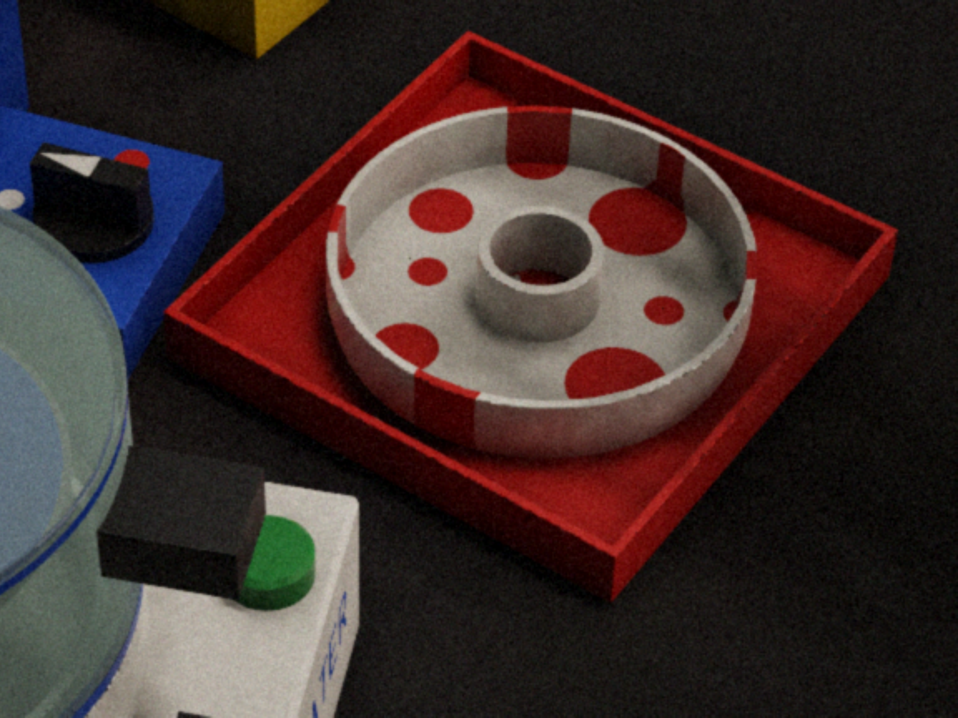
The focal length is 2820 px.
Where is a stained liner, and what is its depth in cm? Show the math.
Pixel: (627, 190)
Opposite edges: (325, 282), (754, 282)
Apparent span = 754 - 325 = 429 px
Physical span ≈ 12.8 cm
Depth = focal length * physical span / apparent span = 2820 * 12.8 / 429 = 84.1 cm
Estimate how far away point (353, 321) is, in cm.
80.7
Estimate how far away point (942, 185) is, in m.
0.88
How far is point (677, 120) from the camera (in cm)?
90.6
